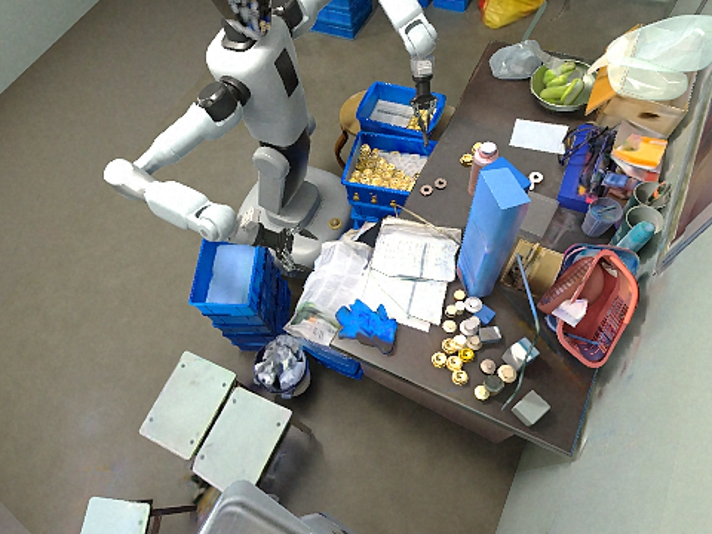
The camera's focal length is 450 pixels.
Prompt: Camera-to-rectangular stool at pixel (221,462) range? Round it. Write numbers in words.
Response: One hundred fifty-five centimetres

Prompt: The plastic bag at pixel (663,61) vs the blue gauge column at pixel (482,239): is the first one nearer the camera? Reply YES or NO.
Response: NO

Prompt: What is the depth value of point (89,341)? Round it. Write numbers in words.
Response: Two hundred twenty-six centimetres

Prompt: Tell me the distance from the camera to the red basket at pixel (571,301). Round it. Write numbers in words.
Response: One hundred fifteen centimetres

